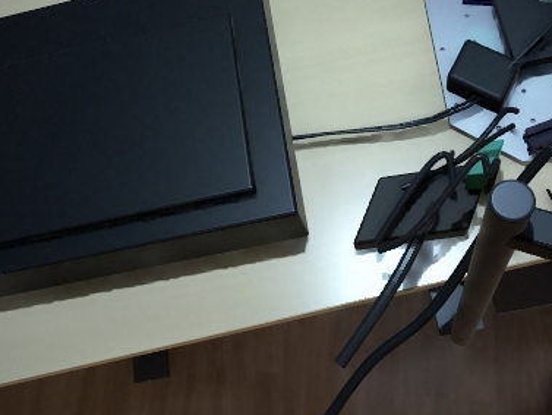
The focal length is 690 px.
Query: Taking depth into account, what's the distance between the spot at (x=224, y=78) and the power supply brick at pixel (x=479, y=63)? Roughly is fine. Don't use digits.
Result: Thirty centimetres
Query: Let me check the distance from the spot at (x=514, y=357) to the spot at (x=81, y=24). Roughly is fine. Don't use digits.
Result: One hundred twelve centimetres
Query: Find the distance between the spot at (x=501, y=15) and the spot at (x=296, y=216). Roughly is fine. Don't use digits.
Result: Thirty-five centimetres
Query: Find the depth of the spot at (x=296, y=216). Roughly is fine. Don't use digits.
Result: Seventy-five centimetres
Query: From this vantage point, how far off is the power supply brick at pixel (x=479, y=63)? Roughly is fine. Don't use digits.
Result: Eighty-one centimetres
Query: What distance is there between the spot at (x=12, y=3) and the spot at (x=434, y=87)? Roughly is fine. Don't use digits.
Result: Sixty-four centimetres
